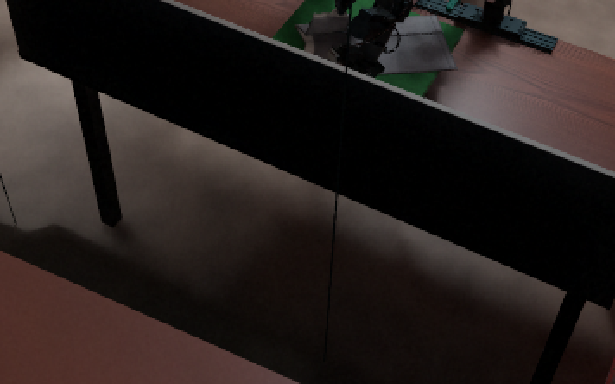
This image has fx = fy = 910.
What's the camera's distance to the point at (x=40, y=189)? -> approx. 3.22 metres
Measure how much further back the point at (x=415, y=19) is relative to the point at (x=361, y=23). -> approx. 0.36 metres
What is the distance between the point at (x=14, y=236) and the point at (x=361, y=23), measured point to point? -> approx. 1.52 metres
